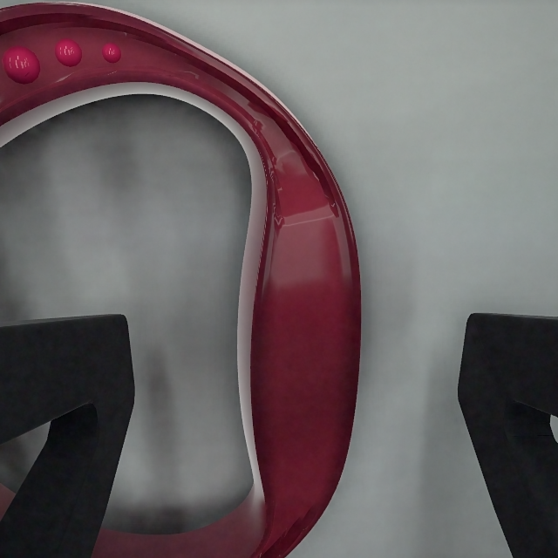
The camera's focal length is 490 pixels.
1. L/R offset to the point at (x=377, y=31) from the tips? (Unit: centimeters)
1.2 cm right.
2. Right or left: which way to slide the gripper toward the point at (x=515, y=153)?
Right.
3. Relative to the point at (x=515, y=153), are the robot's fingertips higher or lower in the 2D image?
Lower.
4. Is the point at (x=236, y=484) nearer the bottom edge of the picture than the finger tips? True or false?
True.
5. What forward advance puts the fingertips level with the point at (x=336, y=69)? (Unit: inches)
0.7 in.
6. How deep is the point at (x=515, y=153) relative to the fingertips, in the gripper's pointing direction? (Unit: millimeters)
17 mm.
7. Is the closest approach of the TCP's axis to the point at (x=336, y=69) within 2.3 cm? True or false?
False.
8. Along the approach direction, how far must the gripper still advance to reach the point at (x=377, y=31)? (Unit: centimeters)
1.7 cm.
